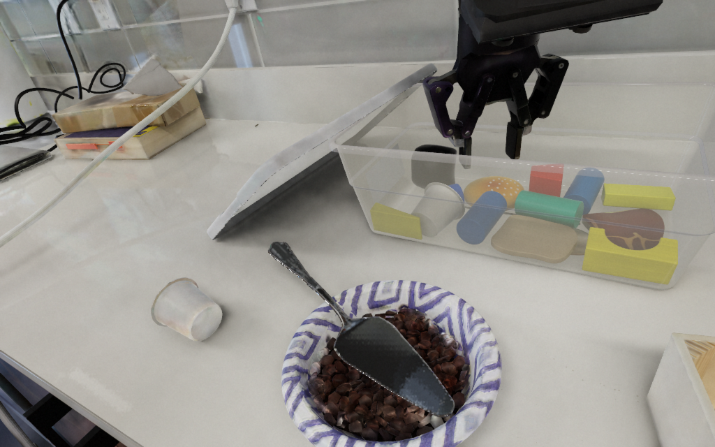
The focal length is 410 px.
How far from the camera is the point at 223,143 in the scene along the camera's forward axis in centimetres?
81.3

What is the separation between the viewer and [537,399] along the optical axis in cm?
27.9

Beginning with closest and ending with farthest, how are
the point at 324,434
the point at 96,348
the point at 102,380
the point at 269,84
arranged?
1. the point at 324,434
2. the point at 102,380
3. the point at 96,348
4. the point at 269,84

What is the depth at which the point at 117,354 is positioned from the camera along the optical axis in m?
0.376

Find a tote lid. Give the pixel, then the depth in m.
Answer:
[298, 154], 0.375 m

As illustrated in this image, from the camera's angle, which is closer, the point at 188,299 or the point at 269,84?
the point at 188,299

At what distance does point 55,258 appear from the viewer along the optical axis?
54.0 cm

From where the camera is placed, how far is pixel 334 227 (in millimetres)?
497

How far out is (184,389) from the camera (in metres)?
0.332

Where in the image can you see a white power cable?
(132, 131)

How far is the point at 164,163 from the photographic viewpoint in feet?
2.535

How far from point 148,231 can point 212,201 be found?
9.5 cm

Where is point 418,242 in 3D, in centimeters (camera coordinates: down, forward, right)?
(2.1, 44.6, 6.6)

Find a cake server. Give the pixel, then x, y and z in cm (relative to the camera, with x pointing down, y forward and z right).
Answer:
(387, 367), at (9.8, 28.0, 2.1)

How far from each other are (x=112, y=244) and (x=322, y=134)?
1.138 feet

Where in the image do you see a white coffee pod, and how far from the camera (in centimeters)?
[176, 304], 36.1 centimeters

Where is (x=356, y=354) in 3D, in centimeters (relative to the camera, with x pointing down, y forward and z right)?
(9.4, 29.4, -0.1)

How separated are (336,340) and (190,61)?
0.847m

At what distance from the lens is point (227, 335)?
1.228 feet

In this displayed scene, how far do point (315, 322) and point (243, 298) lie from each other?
4.87 inches

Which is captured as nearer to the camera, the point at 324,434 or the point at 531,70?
the point at 324,434
